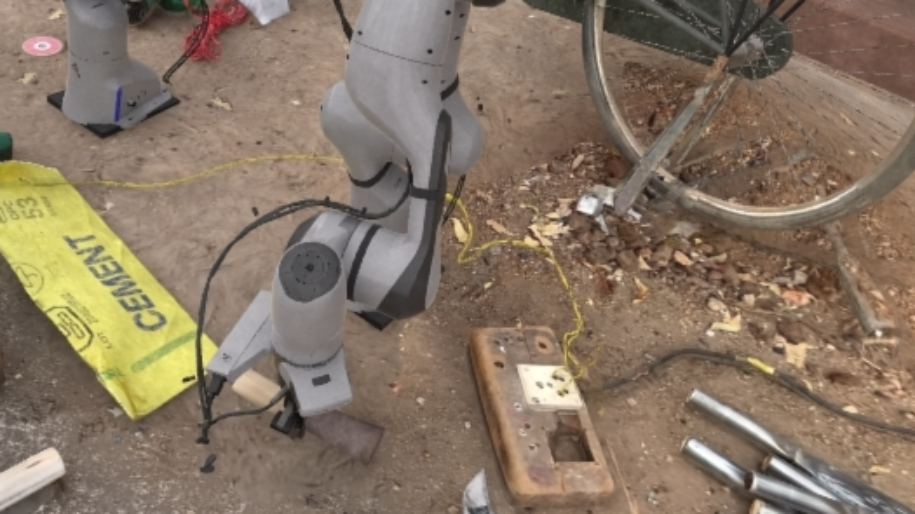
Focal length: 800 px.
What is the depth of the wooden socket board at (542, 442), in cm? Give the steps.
Real size ≈ 29.6 cm
Opposite edges: (504, 327), (565, 508)
Size in the image = √((565 - 504)² + (508 - 327)²) = 191 px
Distance = focal length × real size / size in the image = 800 × 29.6 / 191 = 124.0 cm
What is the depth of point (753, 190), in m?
1.733
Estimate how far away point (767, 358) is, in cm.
148.7
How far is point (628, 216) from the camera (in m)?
1.672
